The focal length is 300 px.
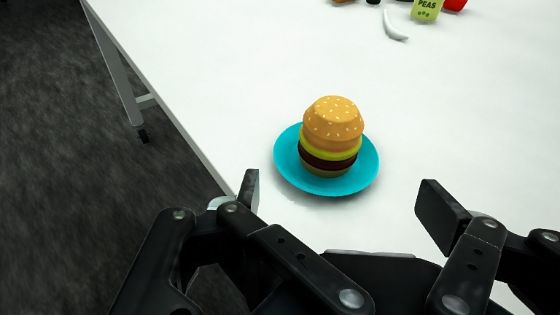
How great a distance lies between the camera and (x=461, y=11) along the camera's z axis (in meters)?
0.562

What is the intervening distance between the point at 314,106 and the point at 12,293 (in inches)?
47.94

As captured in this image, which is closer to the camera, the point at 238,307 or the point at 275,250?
the point at 275,250

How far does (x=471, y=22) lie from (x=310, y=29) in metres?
0.296

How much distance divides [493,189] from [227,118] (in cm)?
26.1

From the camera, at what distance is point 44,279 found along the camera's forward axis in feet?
3.192

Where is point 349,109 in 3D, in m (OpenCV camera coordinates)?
(0.054, -0.038, 0.230)

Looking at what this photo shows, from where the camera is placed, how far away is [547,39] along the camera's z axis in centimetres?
49.0

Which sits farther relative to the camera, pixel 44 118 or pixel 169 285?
pixel 44 118

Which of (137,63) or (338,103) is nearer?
(338,103)

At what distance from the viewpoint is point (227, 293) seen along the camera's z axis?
965 mm

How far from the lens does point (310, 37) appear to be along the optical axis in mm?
459

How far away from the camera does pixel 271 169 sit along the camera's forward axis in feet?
0.883

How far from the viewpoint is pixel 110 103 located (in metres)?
1.625

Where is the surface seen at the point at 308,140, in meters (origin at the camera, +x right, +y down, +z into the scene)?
(0.023, -0.014, 0.239)

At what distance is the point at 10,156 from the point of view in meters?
1.335

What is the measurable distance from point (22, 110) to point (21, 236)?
32.70 inches
